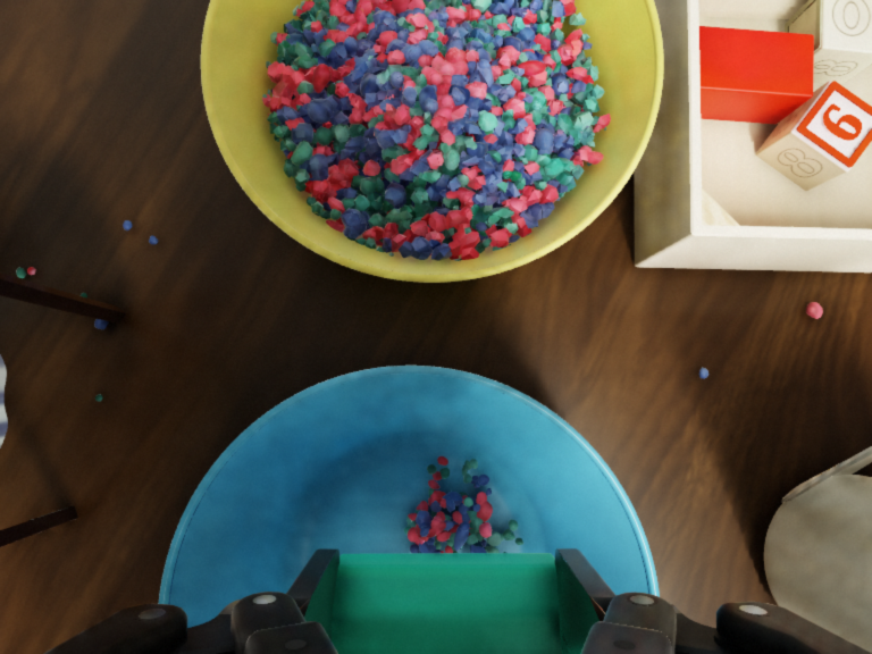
finger-to-number block at pixel 818,136 gap	24.3 centimetres
